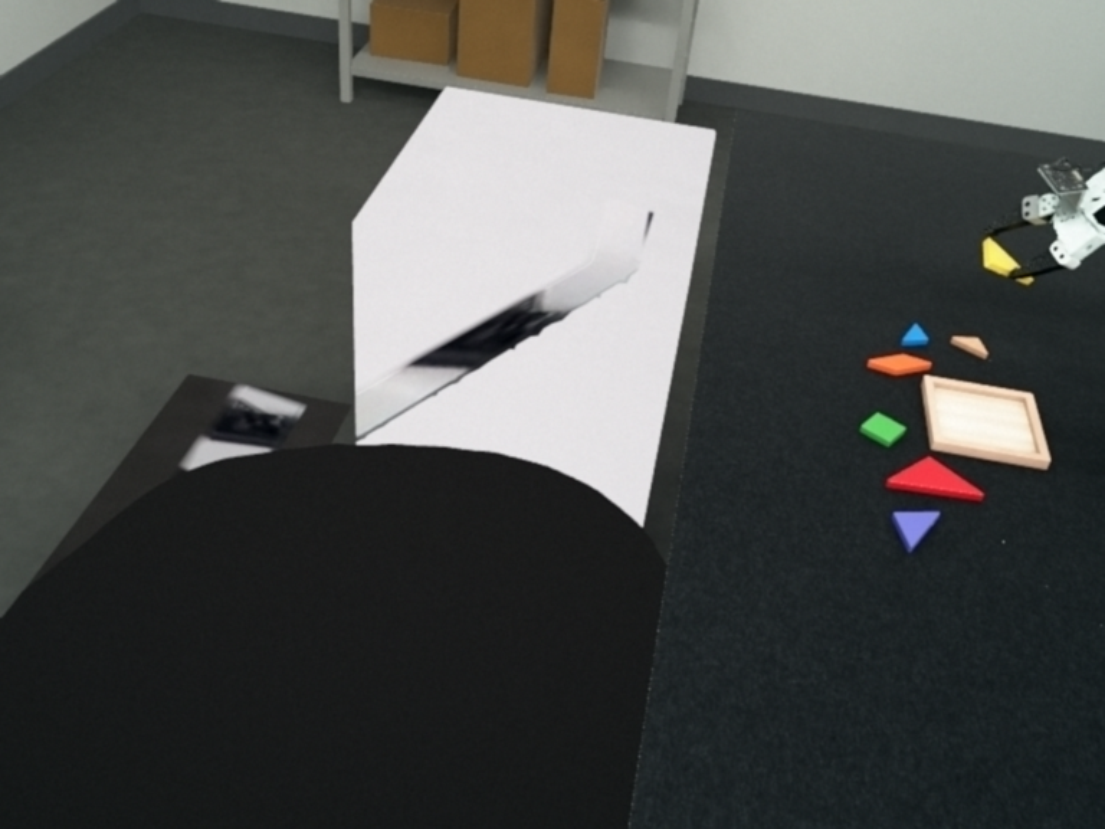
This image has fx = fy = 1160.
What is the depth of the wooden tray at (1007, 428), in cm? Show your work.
Real size ≈ 12.6 cm
Opposite edges: (925, 411), (1042, 432)
Size in pixels = √((1042 − 925)² + (432 − 411)²) = 119 px
Distance from the camera = focal length × real size ÷ size in pixels = 1160 × 12.6 ÷ 119 = 122.8 cm
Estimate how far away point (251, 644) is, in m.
1.146
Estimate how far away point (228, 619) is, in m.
1.163
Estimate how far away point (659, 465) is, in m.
2.334
